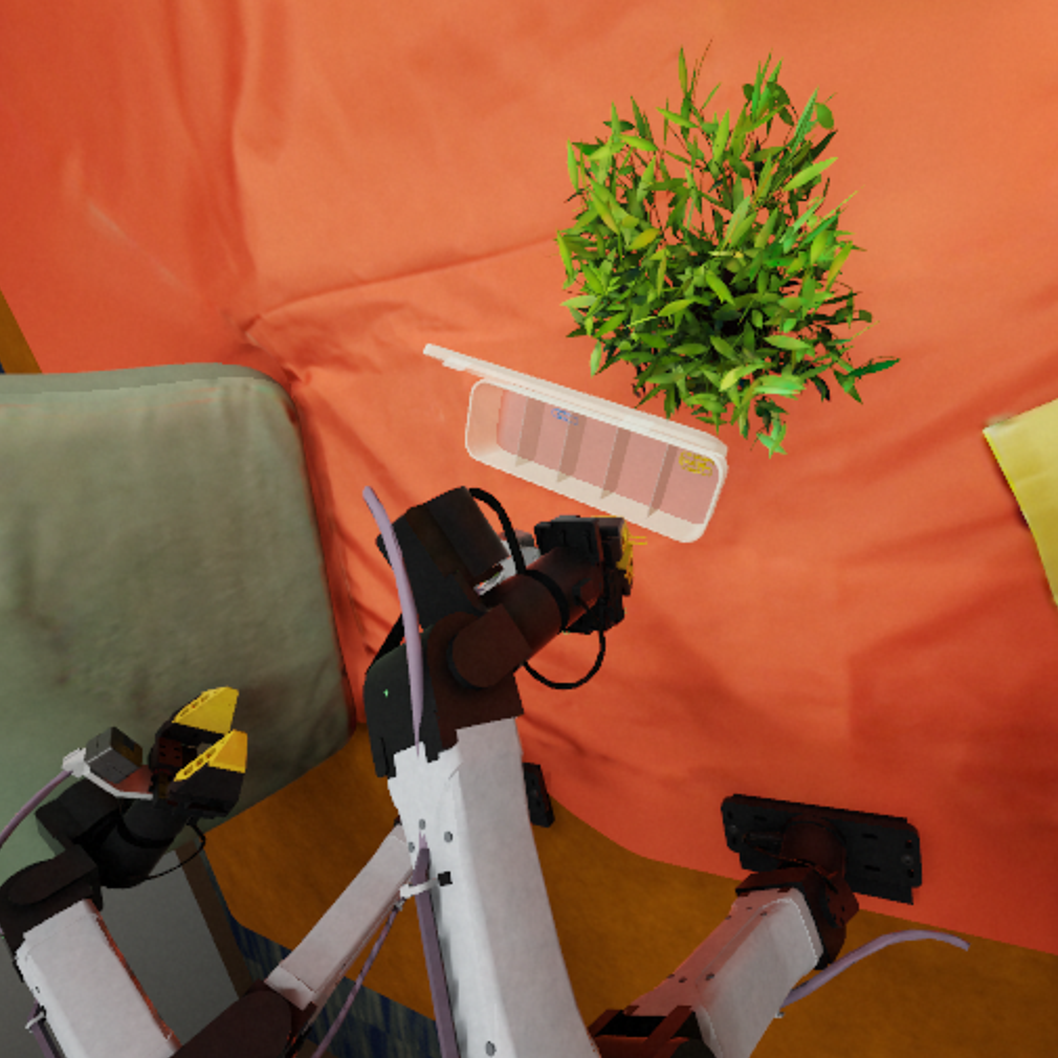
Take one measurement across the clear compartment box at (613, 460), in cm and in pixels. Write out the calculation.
Real size ≈ 28.5 cm
Edge pixels: (469, 412), (718, 495)
Apparent size = √((718 − 469)² + (495 − 412)²) = 262 px
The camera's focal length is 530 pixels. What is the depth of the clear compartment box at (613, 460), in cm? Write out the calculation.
Distance = focal length × real size / apparent size = 530 × 28.5 / 262 = 57.7 cm
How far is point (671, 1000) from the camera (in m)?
0.327
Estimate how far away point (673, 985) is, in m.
0.345
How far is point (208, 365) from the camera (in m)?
0.673
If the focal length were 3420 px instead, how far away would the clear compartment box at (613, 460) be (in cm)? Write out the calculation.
Distance = focal length × real size / apparent size = 3420 × 28.5 / 262 = 372.0 cm
